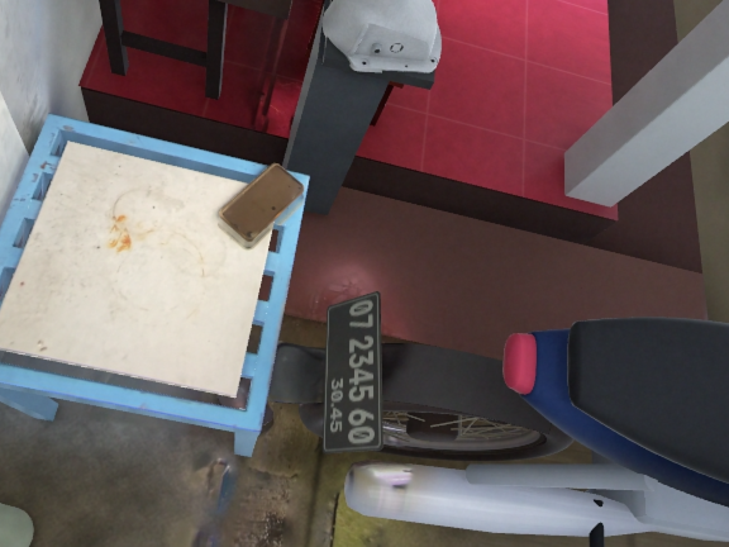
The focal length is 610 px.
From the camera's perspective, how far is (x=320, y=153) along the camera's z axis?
1.358 m

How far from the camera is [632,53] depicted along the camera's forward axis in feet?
7.212

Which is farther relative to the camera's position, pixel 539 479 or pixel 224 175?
pixel 224 175

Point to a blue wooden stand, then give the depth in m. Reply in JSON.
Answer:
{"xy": [55, 136], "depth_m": 1.039}

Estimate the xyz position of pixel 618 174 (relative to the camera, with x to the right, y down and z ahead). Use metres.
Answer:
(0.628, -0.247, 1.554)

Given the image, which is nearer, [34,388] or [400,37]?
[34,388]

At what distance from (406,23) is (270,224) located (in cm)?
41.2

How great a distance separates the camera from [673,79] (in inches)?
52.14

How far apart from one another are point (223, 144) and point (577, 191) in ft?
3.092

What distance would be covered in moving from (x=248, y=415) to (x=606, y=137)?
1.117 meters

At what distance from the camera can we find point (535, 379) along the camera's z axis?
0.791 metres

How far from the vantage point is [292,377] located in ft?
3.371

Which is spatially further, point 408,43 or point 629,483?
point 408,43

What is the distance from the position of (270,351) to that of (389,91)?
0.766 m

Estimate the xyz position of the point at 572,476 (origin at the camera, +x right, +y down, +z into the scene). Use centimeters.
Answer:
(33.4, 32.8, 100.4)

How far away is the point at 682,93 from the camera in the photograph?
4.219 ft

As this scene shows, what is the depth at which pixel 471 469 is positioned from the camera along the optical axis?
1168mm

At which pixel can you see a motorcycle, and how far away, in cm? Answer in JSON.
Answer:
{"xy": [706, 388], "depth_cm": 80.1}

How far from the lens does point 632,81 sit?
2.146 meters

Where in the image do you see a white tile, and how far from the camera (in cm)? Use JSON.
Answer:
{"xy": [139, 247], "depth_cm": 99.2}
